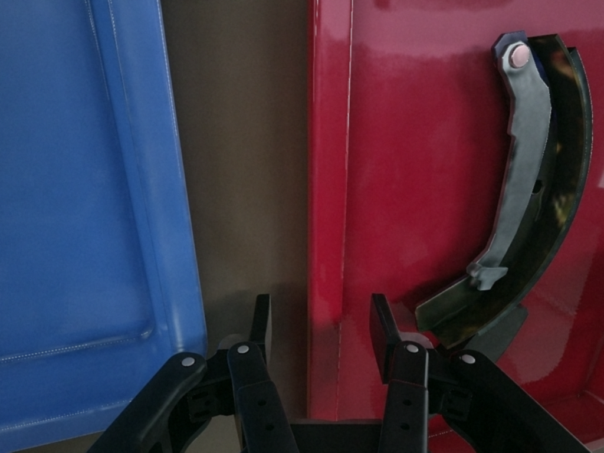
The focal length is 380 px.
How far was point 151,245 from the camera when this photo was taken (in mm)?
138

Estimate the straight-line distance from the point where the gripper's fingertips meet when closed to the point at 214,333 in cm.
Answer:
5.8

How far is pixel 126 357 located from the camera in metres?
0.17

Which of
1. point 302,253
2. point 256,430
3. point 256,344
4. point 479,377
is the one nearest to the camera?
point 256,430

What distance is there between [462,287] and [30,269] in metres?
0.21

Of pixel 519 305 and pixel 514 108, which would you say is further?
pixel 519 305

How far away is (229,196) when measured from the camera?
0.17 meters

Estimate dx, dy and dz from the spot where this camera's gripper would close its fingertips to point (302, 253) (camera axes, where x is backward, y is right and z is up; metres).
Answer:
(-0.009, -0.009, 0.026)

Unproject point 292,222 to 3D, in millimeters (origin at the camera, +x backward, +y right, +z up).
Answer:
(-186, -5, 2)

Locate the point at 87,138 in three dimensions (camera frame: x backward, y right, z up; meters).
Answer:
(-0.145, -0.083, 0.034)

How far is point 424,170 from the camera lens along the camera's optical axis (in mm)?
192

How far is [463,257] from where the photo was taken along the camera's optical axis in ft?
0.72

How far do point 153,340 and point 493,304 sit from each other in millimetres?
178

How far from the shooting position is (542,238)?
201 mm

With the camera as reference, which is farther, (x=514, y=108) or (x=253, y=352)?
(x=514, y=108)

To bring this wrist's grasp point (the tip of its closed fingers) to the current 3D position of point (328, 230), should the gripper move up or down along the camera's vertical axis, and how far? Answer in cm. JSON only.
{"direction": "up", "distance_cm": 3.8}

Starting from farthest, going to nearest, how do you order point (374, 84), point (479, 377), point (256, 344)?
point (374, 84), point (256, 344), point (479, 377)

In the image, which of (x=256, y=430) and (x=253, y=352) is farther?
(x=253, y=352)

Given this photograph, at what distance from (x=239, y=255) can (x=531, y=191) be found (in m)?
0.15

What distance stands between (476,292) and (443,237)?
1.41 inches

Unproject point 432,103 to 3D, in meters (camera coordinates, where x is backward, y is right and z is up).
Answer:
(-0.181, 0.062, 0.059)

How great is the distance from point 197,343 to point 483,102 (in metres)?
0.18

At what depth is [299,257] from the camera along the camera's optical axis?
0.19 m

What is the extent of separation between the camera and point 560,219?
0.634 ft

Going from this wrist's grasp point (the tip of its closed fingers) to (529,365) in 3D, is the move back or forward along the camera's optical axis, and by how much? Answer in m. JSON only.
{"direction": "forward", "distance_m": 0.090}

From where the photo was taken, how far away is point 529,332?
26.2cm

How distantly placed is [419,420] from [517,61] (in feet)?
0.49
